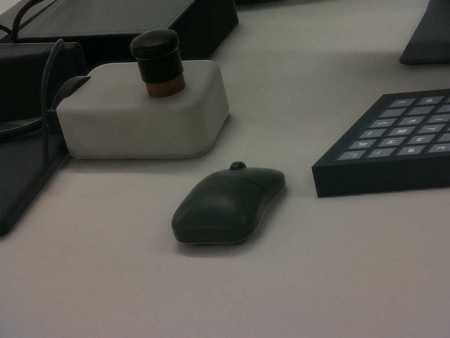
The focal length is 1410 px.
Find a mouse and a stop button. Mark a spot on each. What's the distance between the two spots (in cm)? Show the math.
Mouse: at (221, 202), depth ≈ 86.0 cm
Stop button: at (148, 98), depth ≈ 98.6 cm
Gap across the image ≈ 8.7 cm
Depth gap = 98.6 - 86.0 = 12.6 cm
Distance = √(gap across the image² + depth gap²) = √(8.7² + 12.6²) = 15.3 cm
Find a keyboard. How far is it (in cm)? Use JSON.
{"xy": [411, 137], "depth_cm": 89.4}
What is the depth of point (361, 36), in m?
1.114
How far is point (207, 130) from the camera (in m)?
0.980
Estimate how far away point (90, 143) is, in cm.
100.6
